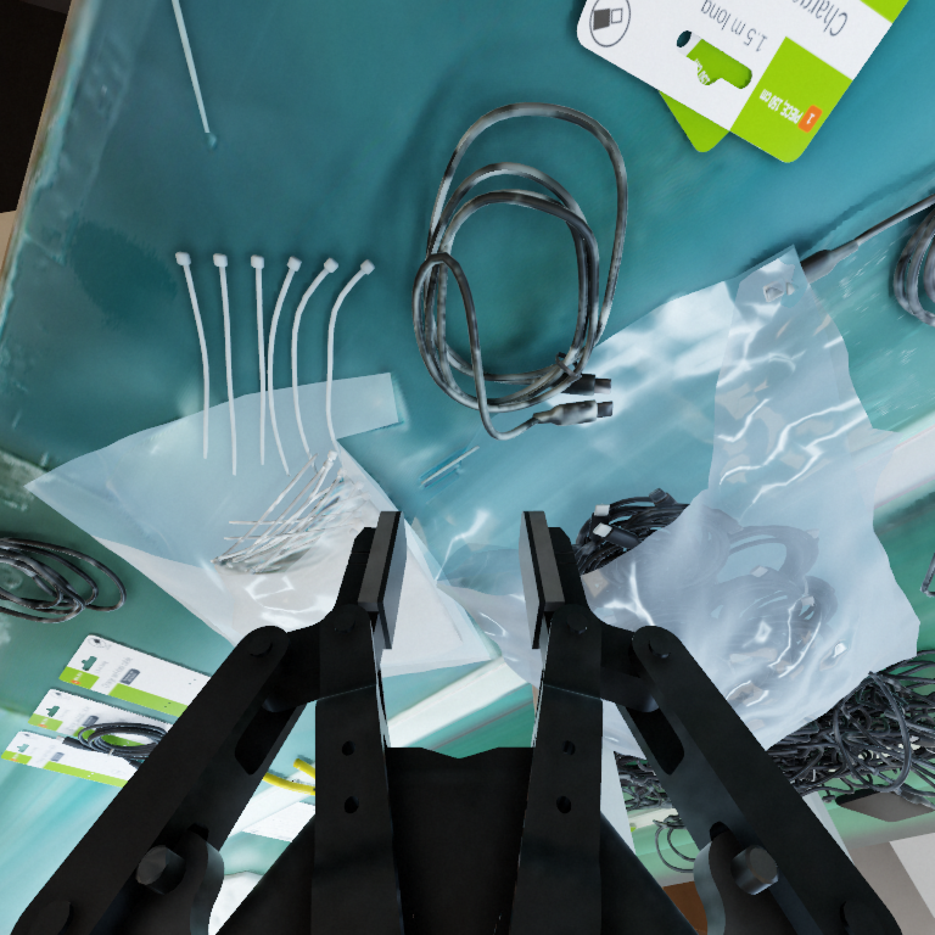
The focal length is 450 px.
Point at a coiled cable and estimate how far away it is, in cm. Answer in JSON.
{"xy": [565, 378], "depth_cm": 21.5}
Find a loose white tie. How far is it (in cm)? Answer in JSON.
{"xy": [331, 263], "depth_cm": 19.9}
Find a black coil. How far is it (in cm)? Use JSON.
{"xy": [55, 577], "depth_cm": 30.8}
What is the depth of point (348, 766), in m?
0.080
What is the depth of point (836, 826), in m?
0.708
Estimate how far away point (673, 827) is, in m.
0.517
